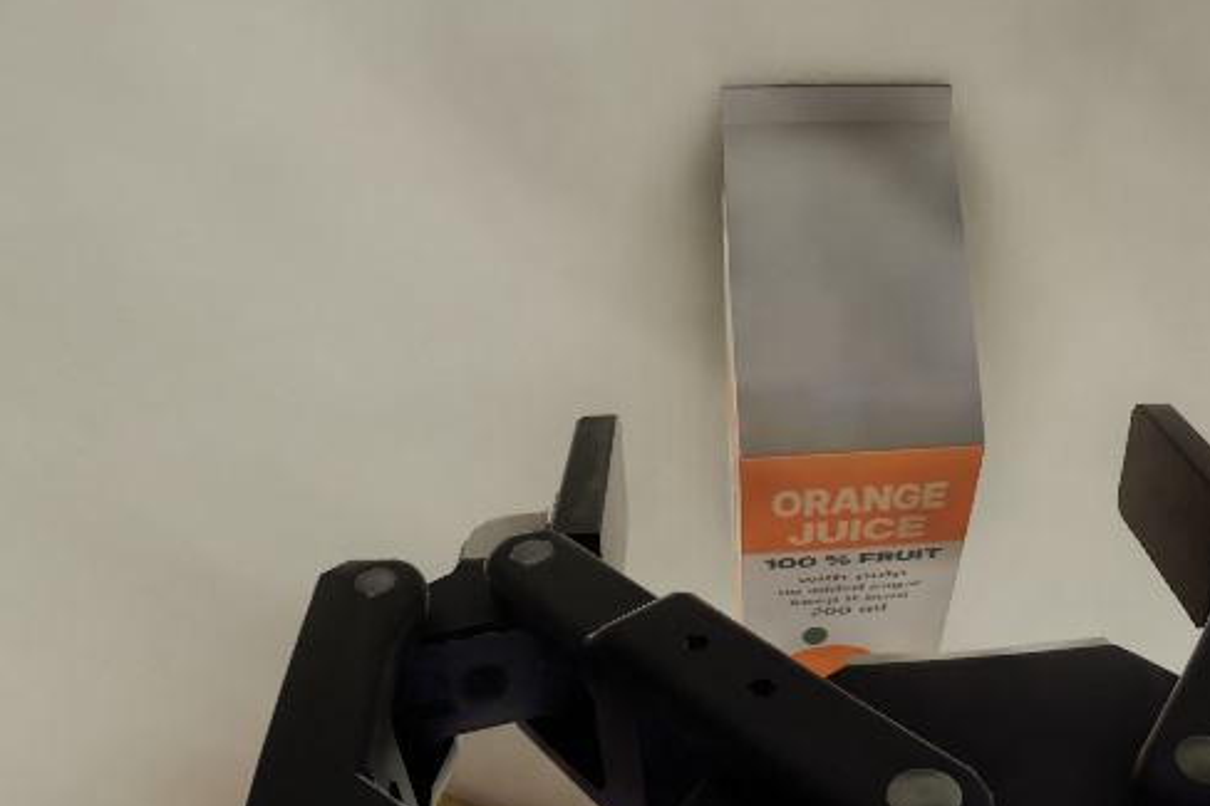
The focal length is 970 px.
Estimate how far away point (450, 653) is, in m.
0.105
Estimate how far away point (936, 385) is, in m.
0.144
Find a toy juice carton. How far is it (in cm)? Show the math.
Position in the image: (849, 430)
Endpoints: (726, 381), (979, 375)
Size in pixels = sqrt((979 - 726)^2 + (381 - 375)^2) = 253 px
Physical size: about 3.8 cm
Depth = focal length * physical size / size in pixels = 970 * 3.8 / 253 = 14.6 cm
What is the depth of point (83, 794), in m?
0.288
